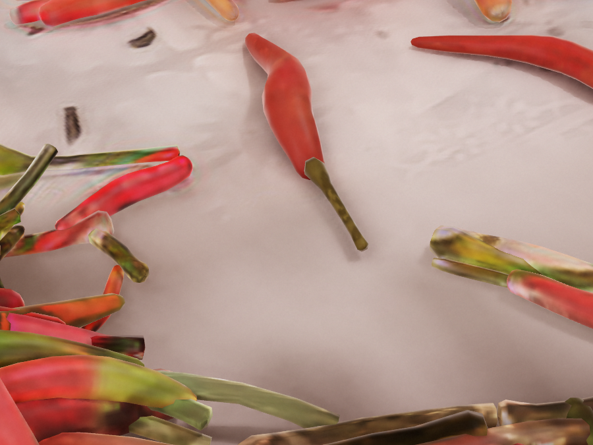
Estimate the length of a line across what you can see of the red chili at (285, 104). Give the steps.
True size ≈ 1.2 cm
Edges: (263, 111), (312, 97)
Size in the image = √((312 - 263)² + (111 - 97)²) = 51 px
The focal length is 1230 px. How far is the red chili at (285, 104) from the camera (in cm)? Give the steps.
Depth = focal length × true size / size in the image = 1230 × 1.2 / 51 = 28.9 cm
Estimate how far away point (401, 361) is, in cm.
23.5
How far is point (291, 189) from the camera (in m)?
0.281
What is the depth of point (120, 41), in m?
0.342
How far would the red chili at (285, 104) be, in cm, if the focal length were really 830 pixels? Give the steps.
Depth = focal length × true size / size in the image = 830 × 1.2 / 51 = 19.5 cm
